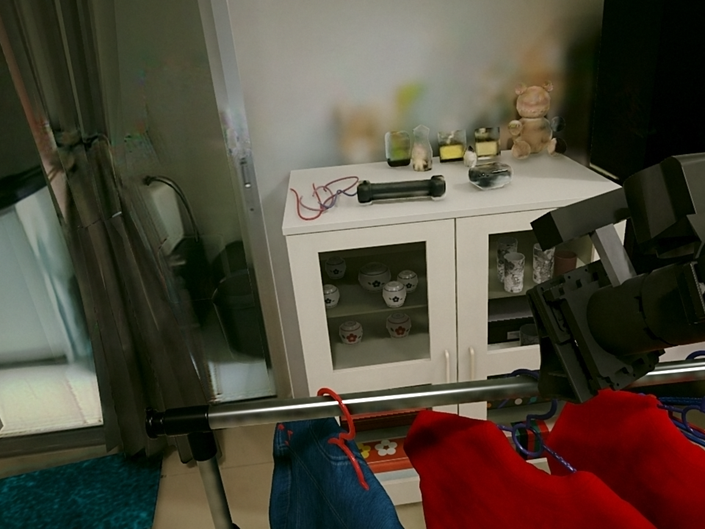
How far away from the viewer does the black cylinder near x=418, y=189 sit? About 4.3 ft
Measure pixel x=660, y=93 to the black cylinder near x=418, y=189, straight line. About 2.0 ft
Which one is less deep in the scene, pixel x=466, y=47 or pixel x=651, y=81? Pixel x=651, y=81
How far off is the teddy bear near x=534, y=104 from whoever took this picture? About 5.1 ft
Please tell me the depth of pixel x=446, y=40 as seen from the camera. About 5.2 ft
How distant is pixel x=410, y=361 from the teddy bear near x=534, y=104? About 2.7 ft
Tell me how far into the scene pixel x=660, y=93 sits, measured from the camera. About 4.0 ft
